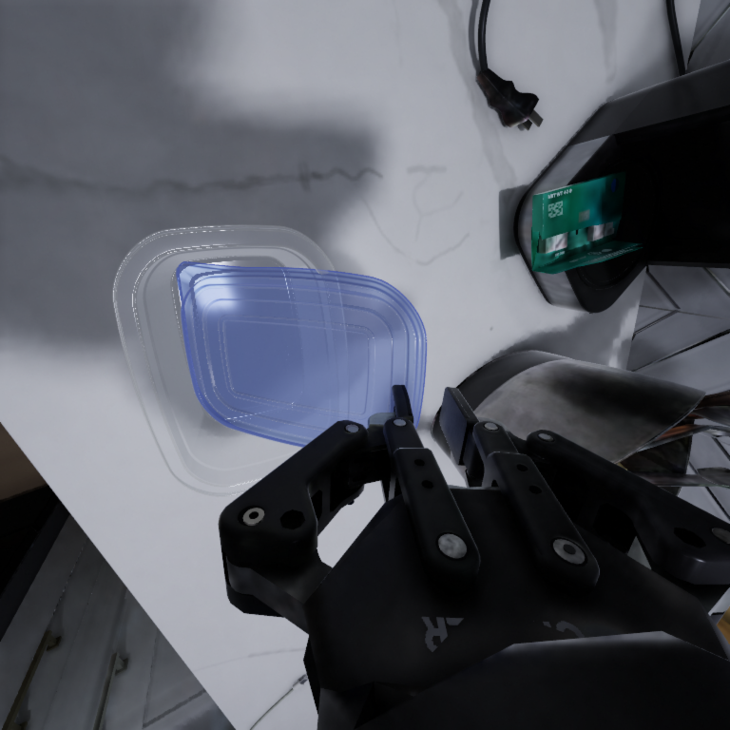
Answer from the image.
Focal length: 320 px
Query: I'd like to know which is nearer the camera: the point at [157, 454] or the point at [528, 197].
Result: point at [157, 454]
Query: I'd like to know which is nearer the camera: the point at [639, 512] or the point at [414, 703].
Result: point at [414, 703]
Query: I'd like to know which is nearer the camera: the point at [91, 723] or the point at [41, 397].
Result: point at [41, 397]
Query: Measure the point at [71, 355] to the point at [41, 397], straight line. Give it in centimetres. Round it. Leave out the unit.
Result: 3
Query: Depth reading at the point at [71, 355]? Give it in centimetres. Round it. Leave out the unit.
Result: 20
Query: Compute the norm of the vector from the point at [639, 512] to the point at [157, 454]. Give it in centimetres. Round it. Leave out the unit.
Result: 28
